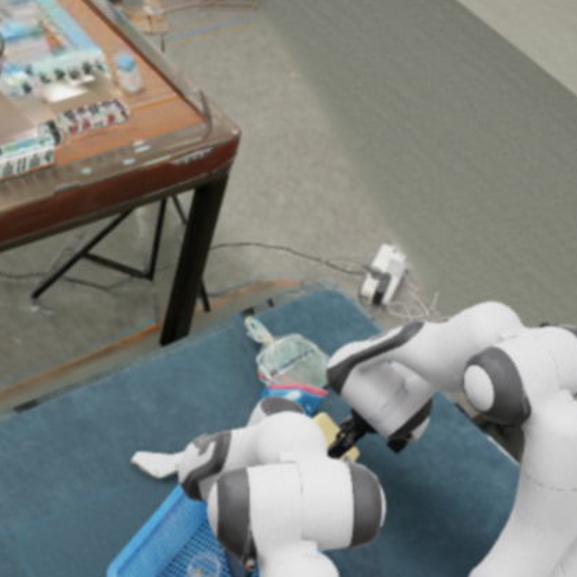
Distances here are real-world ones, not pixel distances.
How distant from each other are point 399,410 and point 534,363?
1.315 ft

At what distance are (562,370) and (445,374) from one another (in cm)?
21.0

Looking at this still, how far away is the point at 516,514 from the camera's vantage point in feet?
6.97

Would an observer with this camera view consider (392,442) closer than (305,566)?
No

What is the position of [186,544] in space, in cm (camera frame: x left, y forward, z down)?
(17.8, 252.4, 44.3)

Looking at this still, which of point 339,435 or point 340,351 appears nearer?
point 340,351

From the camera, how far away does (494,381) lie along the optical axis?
80.03 inches

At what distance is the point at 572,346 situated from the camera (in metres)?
2.10

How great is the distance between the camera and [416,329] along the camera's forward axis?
2.28m

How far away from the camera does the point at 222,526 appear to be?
5.782 feet

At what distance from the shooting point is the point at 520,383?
2.04 m

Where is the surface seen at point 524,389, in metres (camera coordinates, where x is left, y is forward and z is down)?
(-0.331, 2.039, 0.141)

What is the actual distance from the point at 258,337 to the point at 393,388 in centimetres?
53.2

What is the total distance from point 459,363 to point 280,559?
0.55 m

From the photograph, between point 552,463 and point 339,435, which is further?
point 339,435

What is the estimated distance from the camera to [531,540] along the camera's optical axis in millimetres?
2103

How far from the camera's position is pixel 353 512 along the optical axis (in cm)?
177.0
